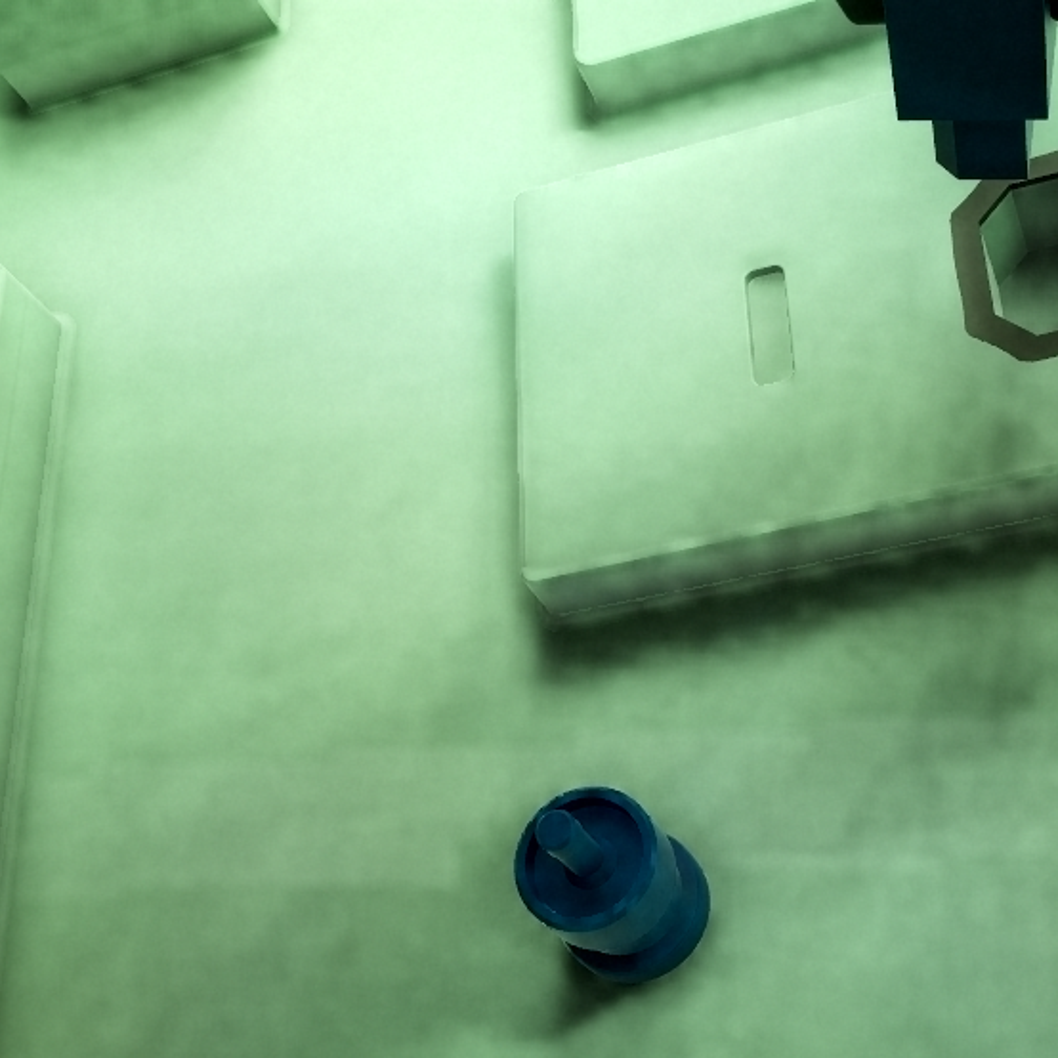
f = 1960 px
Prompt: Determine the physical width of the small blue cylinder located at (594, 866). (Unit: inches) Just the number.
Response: 0.5

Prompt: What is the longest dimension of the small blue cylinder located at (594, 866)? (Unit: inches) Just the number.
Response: 0.8

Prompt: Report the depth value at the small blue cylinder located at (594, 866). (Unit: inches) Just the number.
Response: 6.7

